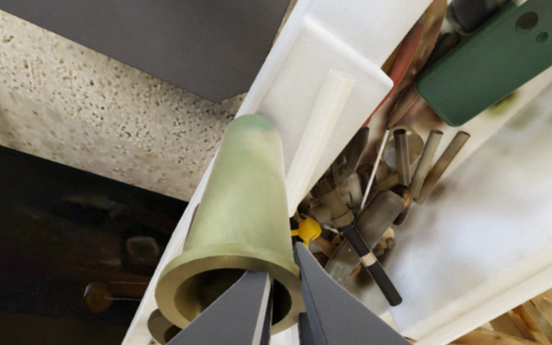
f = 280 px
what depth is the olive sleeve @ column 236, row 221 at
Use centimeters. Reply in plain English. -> Looking through the camera, the olive sleeve @ column 236, row 221 is about 9.9 cm away.
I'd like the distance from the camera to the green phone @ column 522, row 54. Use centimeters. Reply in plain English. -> In this image, the depth of the green phone @ column 522, row 54 is roughly 26.7 cm.
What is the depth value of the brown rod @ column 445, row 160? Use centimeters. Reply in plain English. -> Looking through the camera, the brown rod @ column 445, row 160 is about 36.6 cm away.
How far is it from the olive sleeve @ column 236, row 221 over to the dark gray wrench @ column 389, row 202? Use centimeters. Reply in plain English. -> In the real scene, the olive sleeve @ column 236, row 221 and the dark gray wrench @ column 389, row 202 are separated by 30.4 cm, point to point.
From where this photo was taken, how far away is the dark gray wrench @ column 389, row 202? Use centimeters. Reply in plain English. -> From the look of it, the dark gray wrench @ column 389, row 202 is 35.7 cm from the camera.
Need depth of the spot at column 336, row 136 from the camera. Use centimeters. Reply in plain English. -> The range from the camera to the spot at column 336, row 136 is 19.7 cm.
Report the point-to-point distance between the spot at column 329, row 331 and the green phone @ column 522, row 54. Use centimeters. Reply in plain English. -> The distance separating the spot at column 329, row 331 and the green phone @ column 522, row 54 is roughly 34.1 cm.
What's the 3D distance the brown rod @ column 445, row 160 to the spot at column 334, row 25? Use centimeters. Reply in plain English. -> distance from the brown rod @ column 445, row 160 to the spot at column 334, row 25 is roughly 26.9 cm
